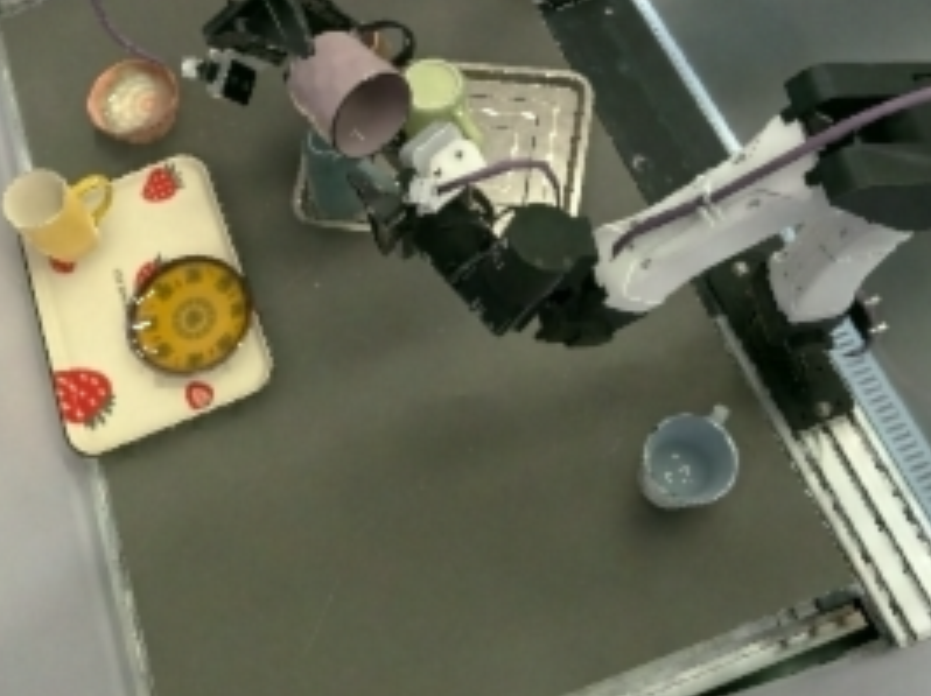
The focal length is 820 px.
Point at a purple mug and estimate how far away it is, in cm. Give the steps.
Position in the image: (341, 75)
Endpoints: (313, 121), (414, 38)
Span in pixels = √((414 - 313)² + (121 - 38)²) = 131 px
Actual span ≈ 11.6 cm
Depth = focal length · actual span / span in pixels = 820 · 11.6 / 131 = 72.6 cm
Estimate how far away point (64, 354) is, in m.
0.992
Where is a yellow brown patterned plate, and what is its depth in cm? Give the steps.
Position in the image: (211, 309)
Endpoints: (126, 316), (251, 316)
Span in pixels = 251 - 126 = 125 px
Actual span ≈ 15.3 cm
Depth = focal length · actual span / span in pixels = 820 · 15.3 / 125 = 100.4 cm
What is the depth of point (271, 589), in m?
0.875
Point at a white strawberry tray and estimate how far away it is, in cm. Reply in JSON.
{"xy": [141, 229], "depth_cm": 104.0}
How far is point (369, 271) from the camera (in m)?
0.988
